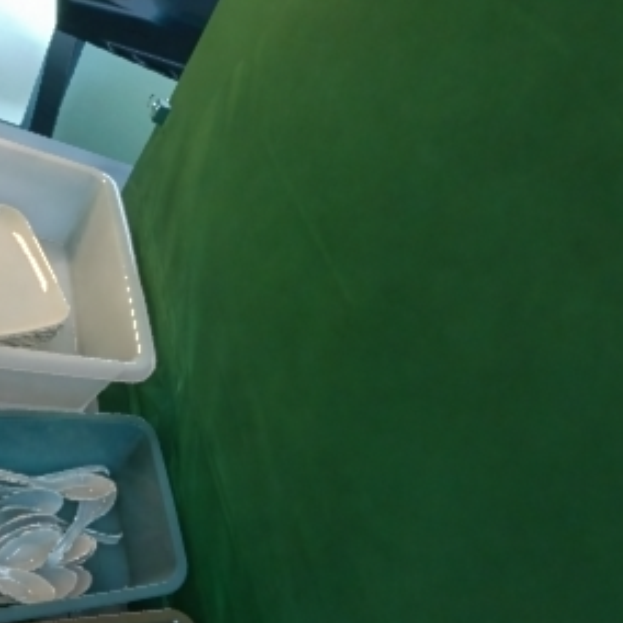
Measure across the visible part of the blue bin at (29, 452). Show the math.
Physical span ~ 22.6 cm
Opposite edges: (23, 410), (23, 620)
Apparent span = 620 - 410 = 210 px
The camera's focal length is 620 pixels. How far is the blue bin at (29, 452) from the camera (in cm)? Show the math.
Depth = focal length * physical span / apparent span = 620 * 22.6 / 210 = 66.7 cm
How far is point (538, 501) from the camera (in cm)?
40.0
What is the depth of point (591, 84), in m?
0.408
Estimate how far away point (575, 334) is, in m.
0.394
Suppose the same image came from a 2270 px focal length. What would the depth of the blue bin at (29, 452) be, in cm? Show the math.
Depth = focal length * physical span / apparent span = 2270 * 22.6 / 210 = 244.3 cm
